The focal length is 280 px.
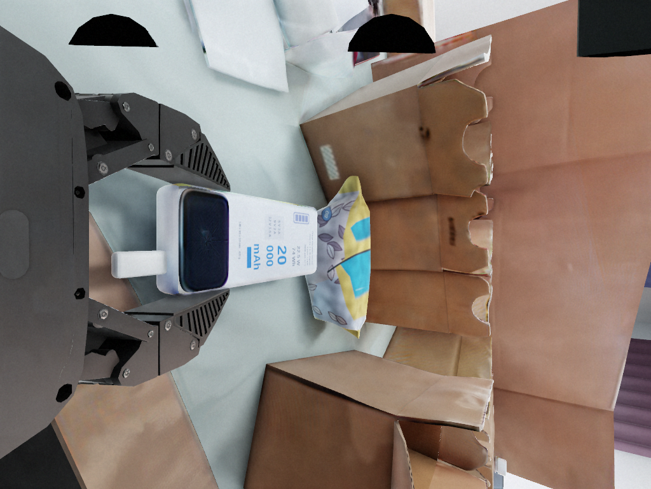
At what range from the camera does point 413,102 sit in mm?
265

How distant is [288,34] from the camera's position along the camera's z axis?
0.935ft

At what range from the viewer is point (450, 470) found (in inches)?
13.50

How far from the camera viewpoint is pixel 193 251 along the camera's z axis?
167 millimetres

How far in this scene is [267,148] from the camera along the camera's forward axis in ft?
0.93

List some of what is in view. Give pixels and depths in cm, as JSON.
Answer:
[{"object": "carton", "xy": [374, 132], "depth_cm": 29.6}]

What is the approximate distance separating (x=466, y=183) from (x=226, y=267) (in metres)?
0.24

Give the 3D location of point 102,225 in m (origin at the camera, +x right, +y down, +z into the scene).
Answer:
(-0.135, -0.011, 0.167)

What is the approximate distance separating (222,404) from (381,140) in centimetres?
30.0

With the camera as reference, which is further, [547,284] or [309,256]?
[547,284]

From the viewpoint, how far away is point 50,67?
0.06 metres

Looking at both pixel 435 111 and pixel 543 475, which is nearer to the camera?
pixel 435 111

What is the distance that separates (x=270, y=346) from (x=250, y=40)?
0.967 feet

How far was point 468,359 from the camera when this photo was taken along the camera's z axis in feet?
1.68

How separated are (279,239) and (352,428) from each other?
166mm

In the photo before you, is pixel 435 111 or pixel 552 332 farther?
pixel 552 332

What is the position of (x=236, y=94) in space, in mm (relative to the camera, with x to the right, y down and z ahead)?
(-80, -136, 249)

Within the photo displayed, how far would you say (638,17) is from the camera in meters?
0.01
